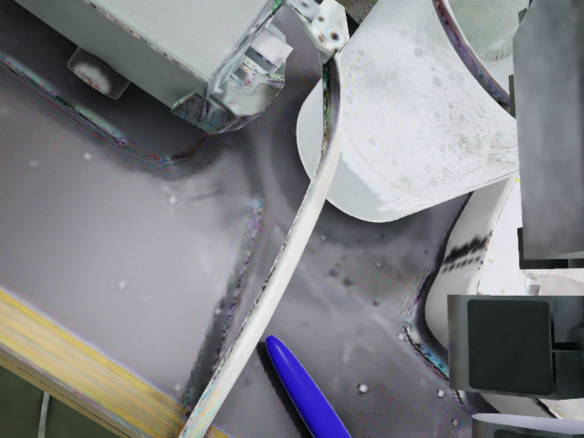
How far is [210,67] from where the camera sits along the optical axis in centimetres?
21.9

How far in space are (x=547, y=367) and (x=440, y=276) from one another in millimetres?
182

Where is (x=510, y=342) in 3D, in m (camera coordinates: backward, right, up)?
(-0.135, 0.049, -0.028)

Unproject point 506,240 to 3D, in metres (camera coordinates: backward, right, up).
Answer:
(-0.331, 0.118, -0.012)

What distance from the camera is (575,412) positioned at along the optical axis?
304 mm

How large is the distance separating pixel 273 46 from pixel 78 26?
0.241 feet

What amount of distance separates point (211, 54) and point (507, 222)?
20.0 centimetres

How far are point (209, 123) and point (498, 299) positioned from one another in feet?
0.463

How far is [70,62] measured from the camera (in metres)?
0.246

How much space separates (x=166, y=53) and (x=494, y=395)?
220mm

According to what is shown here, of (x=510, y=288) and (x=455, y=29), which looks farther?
(x=510, y=288)

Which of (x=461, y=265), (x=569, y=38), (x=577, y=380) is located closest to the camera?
(x=569, y=38)

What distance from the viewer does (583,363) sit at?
13.5 centimetres

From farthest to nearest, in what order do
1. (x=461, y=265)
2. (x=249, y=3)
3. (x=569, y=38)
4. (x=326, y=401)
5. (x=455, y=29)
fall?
(x=461, y=265), (x=326, y=401), (x=249, y=3), (x=455, y=29), (x=569, y=38)

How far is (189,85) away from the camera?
22.8cm

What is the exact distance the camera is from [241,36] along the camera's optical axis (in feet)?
0.711

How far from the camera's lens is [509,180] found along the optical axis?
0.314 m

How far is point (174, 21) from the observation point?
0.214 m

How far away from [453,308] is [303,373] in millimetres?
125

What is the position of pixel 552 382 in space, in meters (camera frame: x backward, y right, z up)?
(-0.131, 0.057, -0.036)

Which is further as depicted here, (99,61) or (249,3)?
(99,61)

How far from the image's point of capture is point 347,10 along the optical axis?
1.108ft

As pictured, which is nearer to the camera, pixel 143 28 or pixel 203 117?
pixel 143 28
